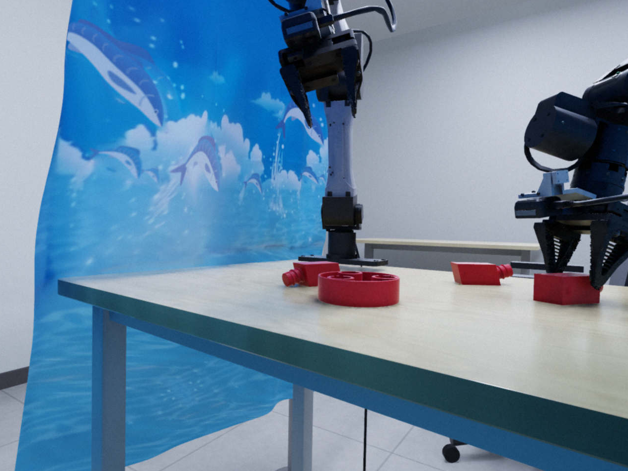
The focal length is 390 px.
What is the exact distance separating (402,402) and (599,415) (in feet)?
0.476

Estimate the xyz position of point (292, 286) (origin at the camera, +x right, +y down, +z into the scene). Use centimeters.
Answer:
(-3.3, 7.7, 59.6)

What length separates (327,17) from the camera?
1.500ft

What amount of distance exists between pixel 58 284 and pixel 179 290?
23.1 cm

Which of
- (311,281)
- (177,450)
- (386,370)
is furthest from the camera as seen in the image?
(177,450)

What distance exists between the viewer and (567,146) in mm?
496

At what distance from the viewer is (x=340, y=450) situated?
147.0 cm

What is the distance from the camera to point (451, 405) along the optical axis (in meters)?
0.243

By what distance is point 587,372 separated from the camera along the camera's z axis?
253 mm

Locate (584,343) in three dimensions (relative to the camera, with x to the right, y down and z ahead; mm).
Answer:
(218, 87, 319)

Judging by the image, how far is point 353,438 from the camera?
1555mm

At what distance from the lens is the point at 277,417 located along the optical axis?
171.1 centimetres

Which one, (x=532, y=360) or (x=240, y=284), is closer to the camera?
(x=532, y=360)

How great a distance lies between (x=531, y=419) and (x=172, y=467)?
1.458 m

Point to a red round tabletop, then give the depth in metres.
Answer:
[343,294], 0.450 metres

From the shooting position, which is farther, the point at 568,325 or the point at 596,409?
the point at 568,325

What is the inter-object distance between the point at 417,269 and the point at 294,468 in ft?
1.997

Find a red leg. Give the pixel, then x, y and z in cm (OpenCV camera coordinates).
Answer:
[569, 284], at (31.3, 6.0, 48.4)

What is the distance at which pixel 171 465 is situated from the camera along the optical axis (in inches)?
53.52
